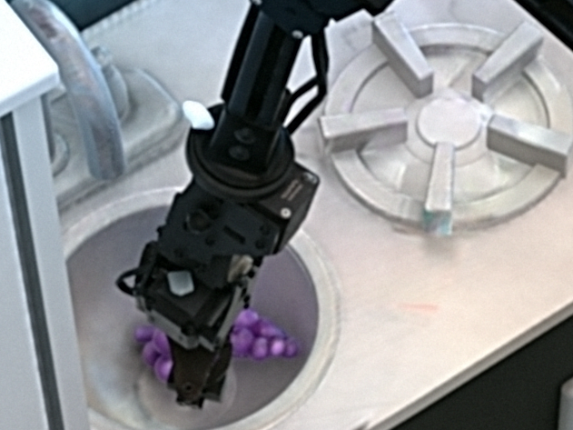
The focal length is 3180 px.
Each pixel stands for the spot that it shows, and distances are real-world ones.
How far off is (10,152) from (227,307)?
10.34 inches

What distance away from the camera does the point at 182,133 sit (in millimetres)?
1673

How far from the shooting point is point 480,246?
1626 millimetres

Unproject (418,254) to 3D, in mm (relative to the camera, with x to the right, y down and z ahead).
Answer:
(67, 20, 1625)

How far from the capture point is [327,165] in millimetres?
1659

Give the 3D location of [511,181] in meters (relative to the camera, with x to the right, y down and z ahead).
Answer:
(0.117, -0.017, 1.648)

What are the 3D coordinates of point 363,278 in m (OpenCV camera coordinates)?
(0.039, 0.032, 1.617)

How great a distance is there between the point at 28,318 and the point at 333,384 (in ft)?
1.095

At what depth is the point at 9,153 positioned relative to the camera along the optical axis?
1203 millimetres

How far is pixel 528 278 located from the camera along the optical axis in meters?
1.614

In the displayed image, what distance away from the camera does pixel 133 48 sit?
1707mm

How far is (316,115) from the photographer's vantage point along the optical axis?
1678 millimetres

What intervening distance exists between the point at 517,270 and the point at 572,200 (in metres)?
0.053

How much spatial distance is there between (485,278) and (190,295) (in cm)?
21.8

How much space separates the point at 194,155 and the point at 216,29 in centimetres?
36.0

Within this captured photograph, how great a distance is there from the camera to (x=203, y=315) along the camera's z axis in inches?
57.11

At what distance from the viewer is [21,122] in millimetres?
1177
